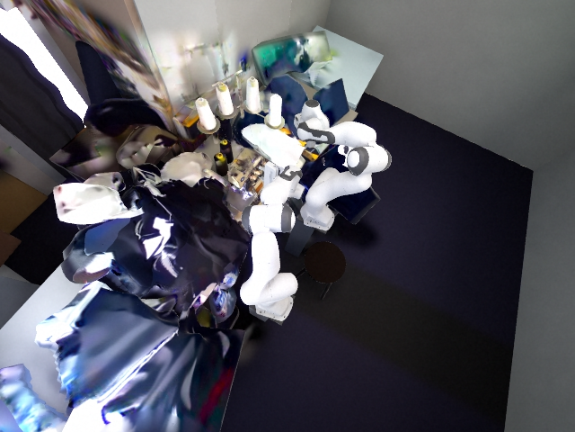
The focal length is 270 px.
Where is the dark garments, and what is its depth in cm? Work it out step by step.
Location: (91, 323)
Opposite edges: (71, 300), (128, 373)
Apparent size = √((128 - 71)² + (373 - 300)²) = 93 px
Real size ≈ 38.8 cm
Depth = focal length × real size / apparent size = 270 × 38.8 / 93 = 112.6 cm
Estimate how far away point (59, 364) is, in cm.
106.0
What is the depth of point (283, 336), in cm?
211.8
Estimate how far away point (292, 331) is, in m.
2.139
